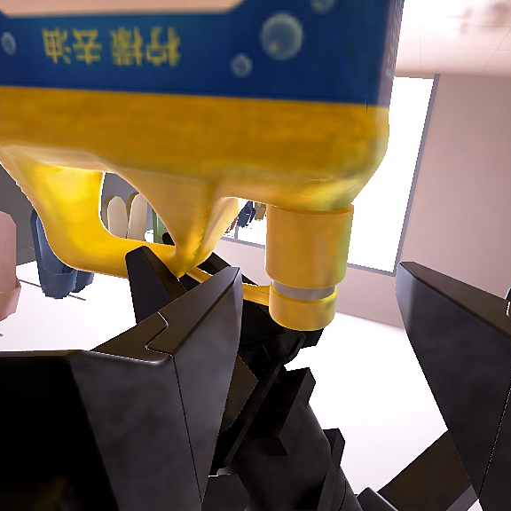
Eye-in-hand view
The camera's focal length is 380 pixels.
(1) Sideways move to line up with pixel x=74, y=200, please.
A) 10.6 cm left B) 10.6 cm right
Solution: A)
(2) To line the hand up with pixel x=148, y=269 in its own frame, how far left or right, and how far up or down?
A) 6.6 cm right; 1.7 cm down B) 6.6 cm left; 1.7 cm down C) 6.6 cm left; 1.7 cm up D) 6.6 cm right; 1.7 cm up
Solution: B)
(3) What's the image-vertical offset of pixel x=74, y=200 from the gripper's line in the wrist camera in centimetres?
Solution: 0.3 cm up
